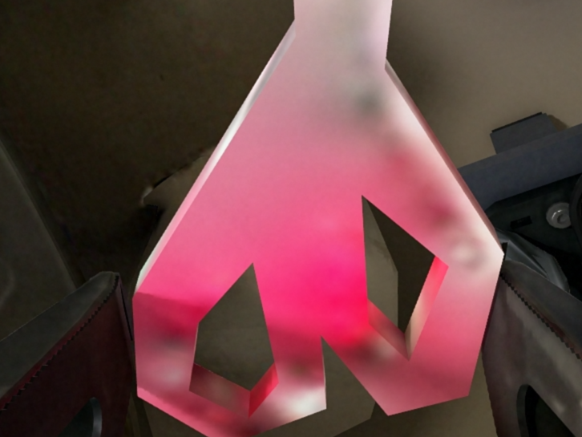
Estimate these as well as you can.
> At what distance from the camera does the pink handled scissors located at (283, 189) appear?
The camera is separated from the pink handled scissors located at (283, 189) by 8 centimetres.
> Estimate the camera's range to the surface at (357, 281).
The distance between the camera and the surface at (357, 281) comes out to 9 centimetres.
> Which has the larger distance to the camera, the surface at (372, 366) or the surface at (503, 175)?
Ranking the surface at (372, 366) and the surface at (503, 175) by depth, the farther comes out as the surface at (503, 175).
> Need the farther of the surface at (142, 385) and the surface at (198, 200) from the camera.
In terms of distance to the camera, between the surface at (142, 385) and the surface at (198, 200) the larger belongs to the surface at (142, 385).
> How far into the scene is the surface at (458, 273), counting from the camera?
Along the camera's viewing axis, the surface at (458, 273) is 9 centimetres out.
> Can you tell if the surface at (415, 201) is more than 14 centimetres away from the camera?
no
